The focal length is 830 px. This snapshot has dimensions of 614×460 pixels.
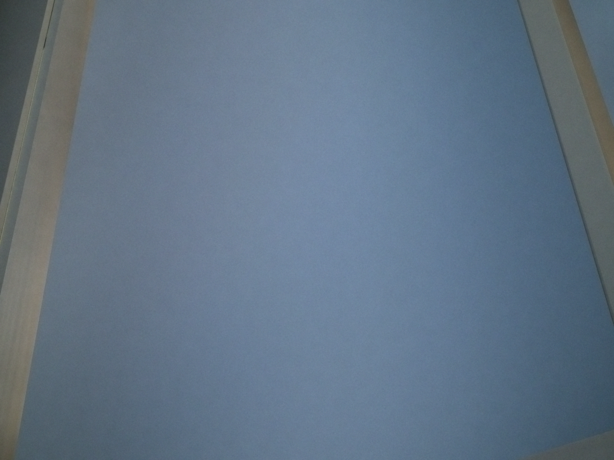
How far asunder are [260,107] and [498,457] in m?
0.176

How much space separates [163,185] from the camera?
13.46 inches

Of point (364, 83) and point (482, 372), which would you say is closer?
point (482, 372)

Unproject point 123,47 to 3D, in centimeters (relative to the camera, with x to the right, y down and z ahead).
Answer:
(-9.8, -9.7, 44.1)

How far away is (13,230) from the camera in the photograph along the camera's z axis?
38.5 centimetres

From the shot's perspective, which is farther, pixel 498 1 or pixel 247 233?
pixel 247 233

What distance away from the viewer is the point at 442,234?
21.7cm

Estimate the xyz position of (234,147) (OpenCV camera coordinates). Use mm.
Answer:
(-27, -31, 314)

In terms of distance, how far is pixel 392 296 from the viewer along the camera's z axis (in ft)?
0.725

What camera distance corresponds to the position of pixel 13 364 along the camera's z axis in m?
0.353

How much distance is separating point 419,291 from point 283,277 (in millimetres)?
57

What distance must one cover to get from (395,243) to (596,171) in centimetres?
7.3

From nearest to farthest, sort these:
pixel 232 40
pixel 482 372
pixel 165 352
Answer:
1. pixel 482 372
2. pixel 165 352
3. pixel 232 40

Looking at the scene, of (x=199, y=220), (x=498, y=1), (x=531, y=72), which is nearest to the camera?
(x=531, y=72)

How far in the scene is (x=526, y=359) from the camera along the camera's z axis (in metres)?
0.183

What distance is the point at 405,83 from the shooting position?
0.256 metres

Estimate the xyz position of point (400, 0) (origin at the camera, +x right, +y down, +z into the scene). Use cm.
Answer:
(3.1, -7.7, 27.7)

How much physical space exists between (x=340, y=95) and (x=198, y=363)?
10.1 centimetres

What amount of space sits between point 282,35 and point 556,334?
0.186 m

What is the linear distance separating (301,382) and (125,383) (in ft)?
0.304

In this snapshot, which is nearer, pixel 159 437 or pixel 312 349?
pixel 312 349

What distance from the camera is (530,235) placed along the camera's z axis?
0.197 meters

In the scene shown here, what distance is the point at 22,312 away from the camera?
14.51 inches
